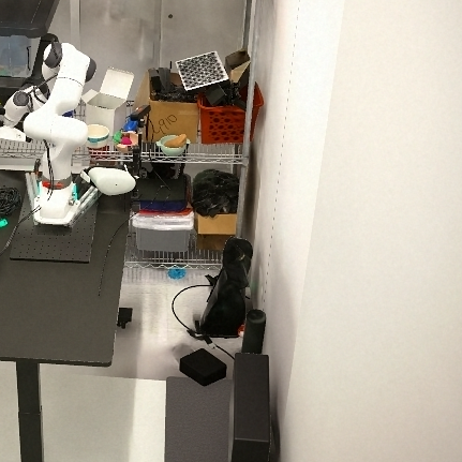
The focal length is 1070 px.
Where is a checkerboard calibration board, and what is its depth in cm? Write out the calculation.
Location: (193, 78)
Edges: (180, 76), (222, 64)
Span in the image = √((222 − 180)² + (76 − 64)²) = 44 px
True span ≈ 20.0 cm
Depth = focal length × true span ÷ span in the image = 1070 × 20.0 ÷ 44 = 486.4 cm
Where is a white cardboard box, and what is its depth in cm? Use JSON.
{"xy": [106, 105], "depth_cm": 501.4}
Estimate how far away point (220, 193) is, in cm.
516.8
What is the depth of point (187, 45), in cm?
570.8
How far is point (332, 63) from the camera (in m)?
3.303
